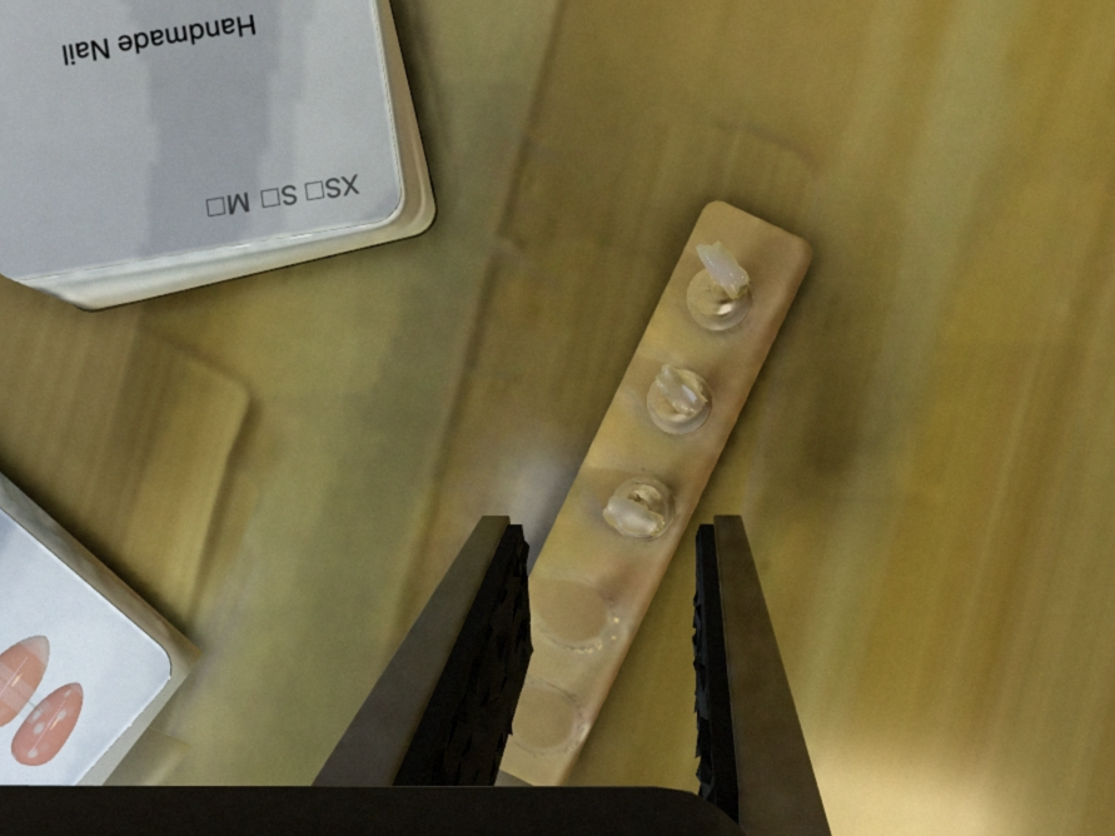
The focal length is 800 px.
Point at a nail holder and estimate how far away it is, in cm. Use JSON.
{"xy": [642, 501], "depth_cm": 13.8}
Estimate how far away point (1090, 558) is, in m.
0.156
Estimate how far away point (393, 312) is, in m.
0.157
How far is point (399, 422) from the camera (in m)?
0.157
